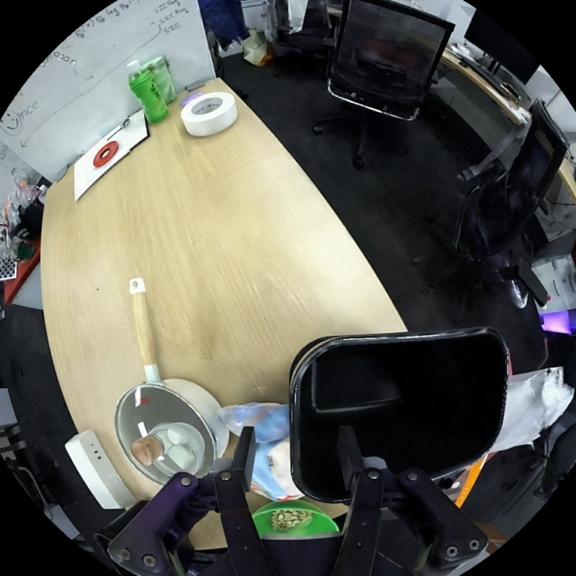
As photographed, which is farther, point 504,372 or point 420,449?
point 420,449

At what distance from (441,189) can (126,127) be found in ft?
5.894

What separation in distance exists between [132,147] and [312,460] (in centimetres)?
74.8

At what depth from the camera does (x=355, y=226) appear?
1.197 meters

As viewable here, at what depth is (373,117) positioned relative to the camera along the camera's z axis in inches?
48.86

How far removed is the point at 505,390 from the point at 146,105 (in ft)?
2.789

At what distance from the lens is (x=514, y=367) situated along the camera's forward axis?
0.990 metres

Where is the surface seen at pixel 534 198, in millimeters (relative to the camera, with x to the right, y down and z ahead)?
(732, -266, 361)

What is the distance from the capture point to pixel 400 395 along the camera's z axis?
0.276 meters

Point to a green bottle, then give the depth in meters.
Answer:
(148, 95), 0.366 meters

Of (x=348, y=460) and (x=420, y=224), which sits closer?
(x=348, y=460)

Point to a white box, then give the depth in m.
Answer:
(88, 452), 0.251 m

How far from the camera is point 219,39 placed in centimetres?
73.5

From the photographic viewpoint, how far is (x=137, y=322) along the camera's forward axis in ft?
0.881

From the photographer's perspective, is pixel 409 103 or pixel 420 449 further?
pixel 409 103

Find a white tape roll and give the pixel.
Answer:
[217,109]

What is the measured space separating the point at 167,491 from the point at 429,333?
17.5 centimetres

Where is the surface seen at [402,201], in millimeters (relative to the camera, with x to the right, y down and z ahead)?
(708, -539, 1242)

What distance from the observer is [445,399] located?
8.08 inches

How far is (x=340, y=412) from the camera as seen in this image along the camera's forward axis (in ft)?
0.886
